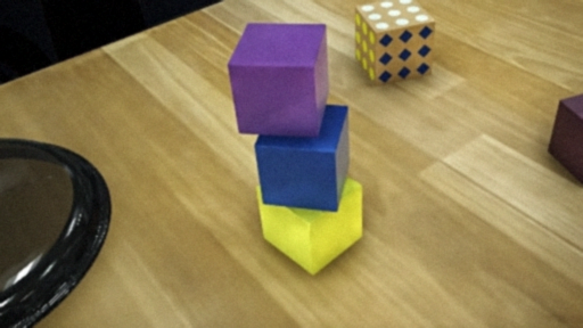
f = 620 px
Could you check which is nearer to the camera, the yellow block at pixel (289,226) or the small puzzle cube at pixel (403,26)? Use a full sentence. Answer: Comparing the yellow block at pixel (289,226) with the small puzzle cube at pixel (403,26), the nearer to the camera is the yellow block.
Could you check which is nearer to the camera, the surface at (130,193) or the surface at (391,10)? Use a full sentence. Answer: Comparing the surface at (130,193) with the surface at (391,10), the nearer to the camera is the surface at (130,193).
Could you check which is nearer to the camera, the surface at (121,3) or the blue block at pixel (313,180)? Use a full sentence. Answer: Comparing the surface at (121,3) with the blue block at pixel (313,180), the nearer to the camera is the blue block at pixel (313,180).
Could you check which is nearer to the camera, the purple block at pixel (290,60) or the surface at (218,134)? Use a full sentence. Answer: Comparing the purple block at pixel (290,60) with the surface at (218,134), the nearer to the camera is the purple block at pixel (290,60).
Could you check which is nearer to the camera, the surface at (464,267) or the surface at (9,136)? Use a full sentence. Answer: Comparing the surface at (464,267) with the surface at (9,136), the nearer to the camera is the surface at (464,267).
